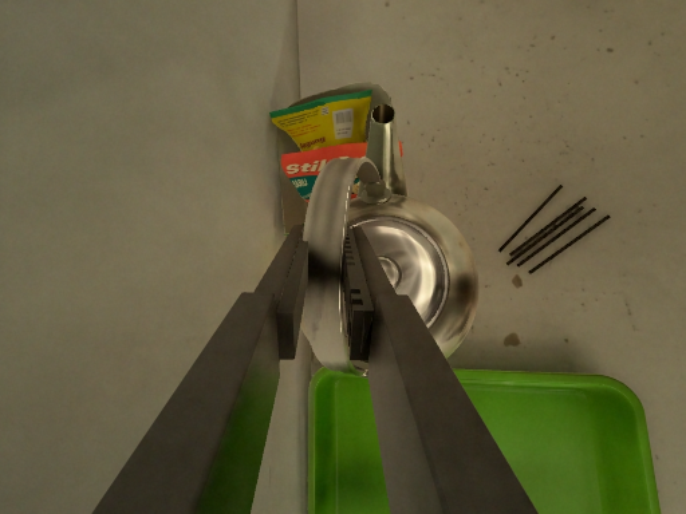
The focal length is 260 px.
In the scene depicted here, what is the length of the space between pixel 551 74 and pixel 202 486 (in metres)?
0.563

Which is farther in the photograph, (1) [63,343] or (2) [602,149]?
(2) [602,149]

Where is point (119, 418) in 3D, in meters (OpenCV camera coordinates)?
(-0.118, 0.086, 0.140)

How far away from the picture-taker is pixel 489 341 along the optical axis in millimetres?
354

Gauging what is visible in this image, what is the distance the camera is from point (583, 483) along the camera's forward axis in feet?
1.005

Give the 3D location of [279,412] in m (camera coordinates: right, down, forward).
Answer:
(-0.073, 0.179, 0.303)

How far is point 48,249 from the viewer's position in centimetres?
11.9

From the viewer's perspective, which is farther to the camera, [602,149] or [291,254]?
[602,149]

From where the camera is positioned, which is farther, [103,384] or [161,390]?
[161,390]

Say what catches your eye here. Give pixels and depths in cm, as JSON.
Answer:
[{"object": "steel kettle", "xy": [381, 186], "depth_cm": 15.0}]

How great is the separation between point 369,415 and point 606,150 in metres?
0.486

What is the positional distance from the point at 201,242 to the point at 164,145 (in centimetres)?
7.3

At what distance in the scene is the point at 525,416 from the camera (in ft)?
1.078

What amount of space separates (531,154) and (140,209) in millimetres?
464

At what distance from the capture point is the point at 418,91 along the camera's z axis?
43.2 centimetres

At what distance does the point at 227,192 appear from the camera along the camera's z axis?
249mm

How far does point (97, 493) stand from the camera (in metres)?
0.127

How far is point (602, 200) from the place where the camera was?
0.349 m
